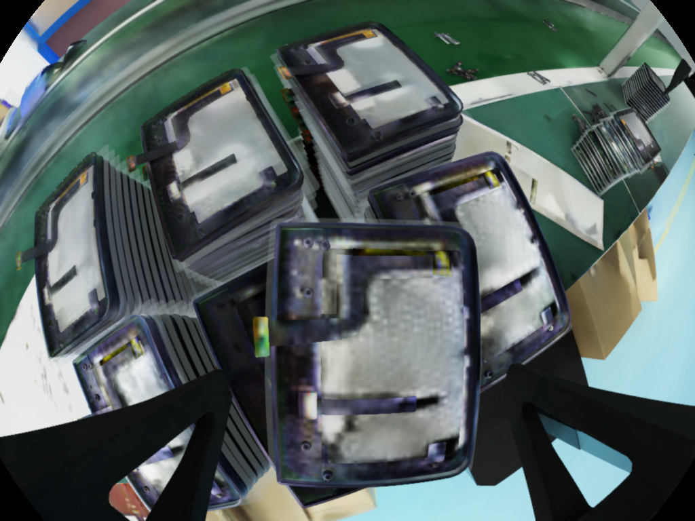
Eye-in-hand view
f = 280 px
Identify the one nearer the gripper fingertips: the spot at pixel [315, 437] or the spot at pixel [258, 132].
The spot at pixel [315, 437]

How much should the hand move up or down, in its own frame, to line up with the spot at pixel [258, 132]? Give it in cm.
9.6cm up

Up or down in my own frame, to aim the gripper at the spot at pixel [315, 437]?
Down

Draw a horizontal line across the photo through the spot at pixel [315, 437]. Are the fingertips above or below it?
Above

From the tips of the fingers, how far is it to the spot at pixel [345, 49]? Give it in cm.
21.7cm

